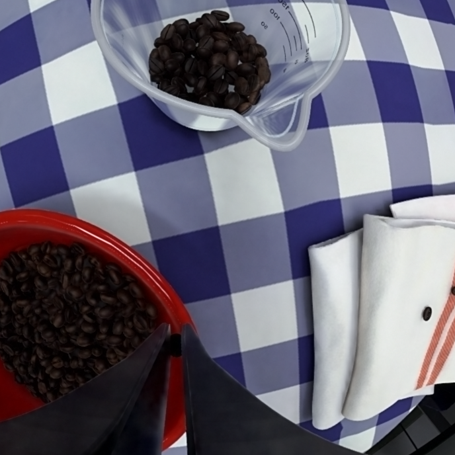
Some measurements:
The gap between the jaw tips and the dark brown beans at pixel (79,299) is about 8 centimeters.
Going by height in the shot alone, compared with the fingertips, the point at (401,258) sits higher.
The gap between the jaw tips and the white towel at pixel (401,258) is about 12 centimeters.
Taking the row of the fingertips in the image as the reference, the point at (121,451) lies below it.
